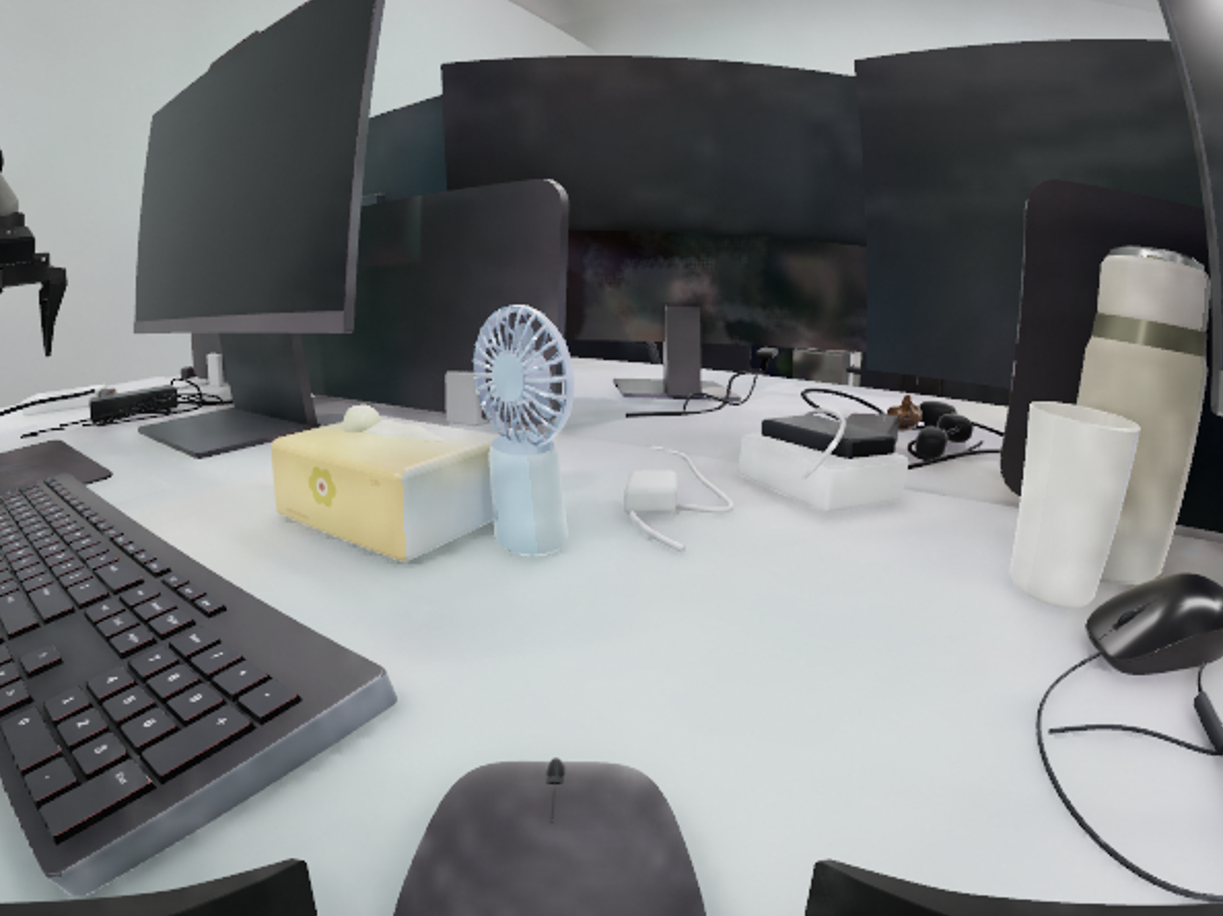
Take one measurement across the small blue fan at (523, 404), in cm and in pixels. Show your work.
True size ≈ 13.8 cm
Edge pixels: (523, 304), (523, 555)
Apparent size = 555 − 304 = 251 px
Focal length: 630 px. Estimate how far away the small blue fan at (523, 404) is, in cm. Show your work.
Distance = focal length × true size / apparent size = 630 × 13.8 / 251 = 34.6 cm
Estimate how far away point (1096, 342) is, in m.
0.284
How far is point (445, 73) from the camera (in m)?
0.723
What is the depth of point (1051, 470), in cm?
25.3
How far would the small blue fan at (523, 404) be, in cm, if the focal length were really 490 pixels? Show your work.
Distance = focal length × true size / apparent size = 490 × 13.8 / 251 = 26.9 cm
